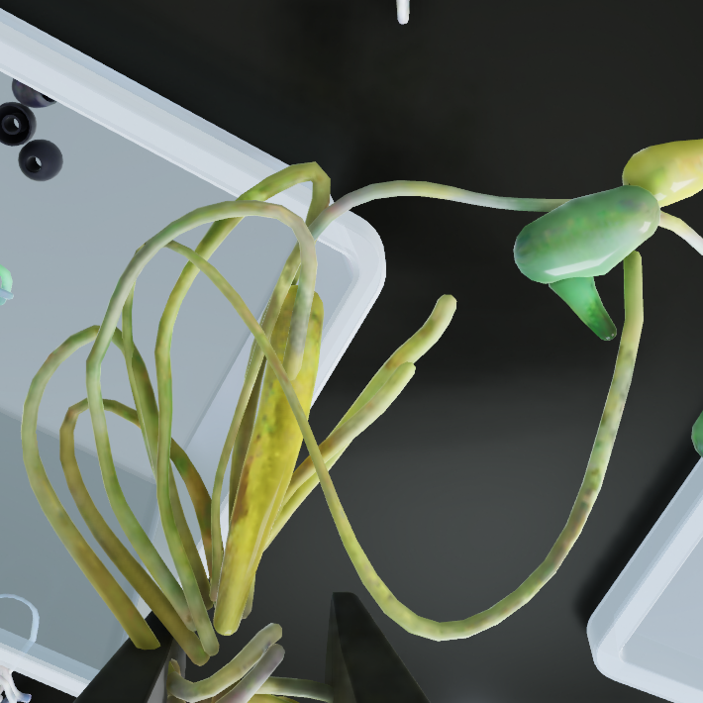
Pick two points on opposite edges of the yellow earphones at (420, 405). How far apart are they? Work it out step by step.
True span ≈ 4.4 cm
Opposite edges: (397, 180), (446, 640)
Apparent span = √((446 − 397)² + (640 − 180)²) = 463 px
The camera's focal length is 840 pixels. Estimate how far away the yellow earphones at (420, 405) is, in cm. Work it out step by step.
Depth = focal length × true span / apparent span = 840 × 4.4 / 463 = 8.0 cm
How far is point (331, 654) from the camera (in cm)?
10.3
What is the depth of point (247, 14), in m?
0.205
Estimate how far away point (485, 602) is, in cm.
26.2
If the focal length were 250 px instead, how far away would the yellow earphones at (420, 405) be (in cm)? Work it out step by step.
Depth = focal length × true span / apparent span = 250 × 4.4 / 463 = 2.4 cm
